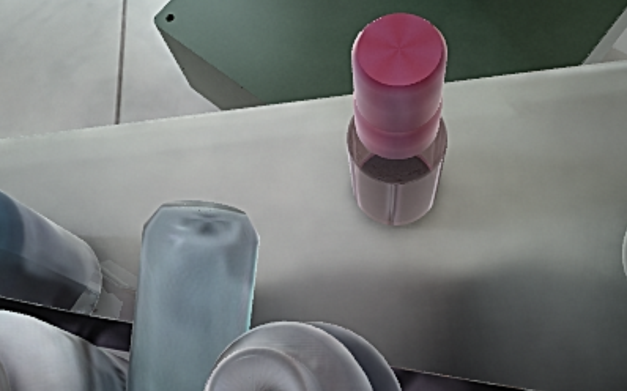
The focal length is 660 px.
Q1. Looking at this photo, is the point at x=194, y=76 or the point at x=481, y=33 farther from where the picture was taken?
[A] the point at x=481, y=33
[B] the point at x=194, y=76
A1. B

Q2. Looking at this photo, is the point at x=37, y=338 or the point at x=326, y=70 farther from where the picture was taken?
[A] the point at x=326, y=70
[B] the point at x=37, y=338
A2. A

Q3. Looking at this photo, is the point at x=106, y=350 or the point at x=178, y=0 farther from where the picture was taken?
[A] the point at x=106, y=350
[B] the point at x=178, y=0
A3. B

